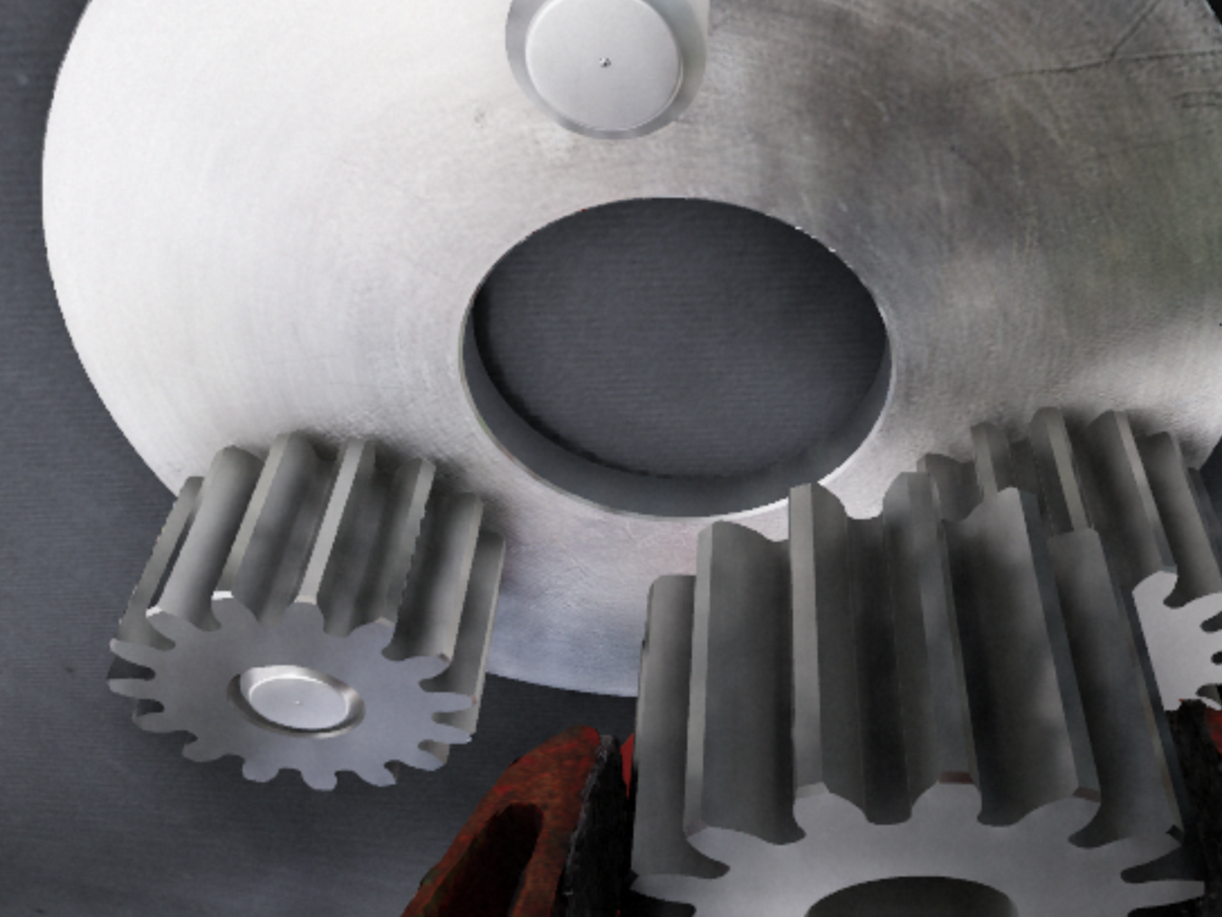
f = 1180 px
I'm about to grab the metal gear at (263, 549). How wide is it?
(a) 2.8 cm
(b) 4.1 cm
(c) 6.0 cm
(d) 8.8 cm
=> (b)
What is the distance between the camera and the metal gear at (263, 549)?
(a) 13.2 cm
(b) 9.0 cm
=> (a)
